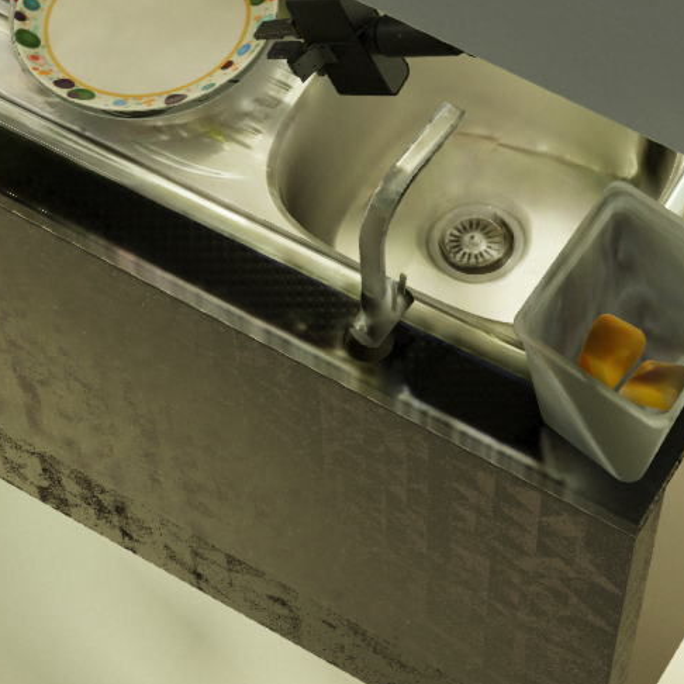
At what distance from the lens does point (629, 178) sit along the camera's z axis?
9.828ft

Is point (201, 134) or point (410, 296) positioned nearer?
point (410, 296)

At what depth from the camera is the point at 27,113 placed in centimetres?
286.2

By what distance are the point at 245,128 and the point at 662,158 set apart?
1.563 feet

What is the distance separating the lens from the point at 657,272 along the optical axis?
269.9cm

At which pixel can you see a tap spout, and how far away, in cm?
(429, 140), 254.9 cm

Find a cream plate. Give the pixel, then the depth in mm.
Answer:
[118, 9], 2908 mm

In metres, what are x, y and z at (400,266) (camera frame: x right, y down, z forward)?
(0.068, -0.088, 2.973)

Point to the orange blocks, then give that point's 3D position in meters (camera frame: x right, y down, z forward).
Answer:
(655, 391), at (0.311, 0.050, 2.544)

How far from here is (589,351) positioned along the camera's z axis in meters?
2.560

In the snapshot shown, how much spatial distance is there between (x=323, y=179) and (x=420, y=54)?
342 mm

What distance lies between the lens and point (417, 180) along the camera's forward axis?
9.942ft

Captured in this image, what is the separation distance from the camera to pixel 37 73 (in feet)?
9.316

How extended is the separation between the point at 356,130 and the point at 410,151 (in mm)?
495

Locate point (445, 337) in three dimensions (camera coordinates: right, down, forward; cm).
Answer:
(11.0, -0.5, 270.9)

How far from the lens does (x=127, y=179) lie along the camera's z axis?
2.815 meters

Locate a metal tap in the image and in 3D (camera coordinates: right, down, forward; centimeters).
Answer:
(375, 338), at (3.4, -0.4, 266.0)

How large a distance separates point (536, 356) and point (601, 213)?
17.5 cm

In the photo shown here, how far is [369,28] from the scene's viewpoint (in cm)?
271.8

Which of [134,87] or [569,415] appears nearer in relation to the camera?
[569,415]

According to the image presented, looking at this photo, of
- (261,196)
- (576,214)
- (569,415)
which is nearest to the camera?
(569,415)
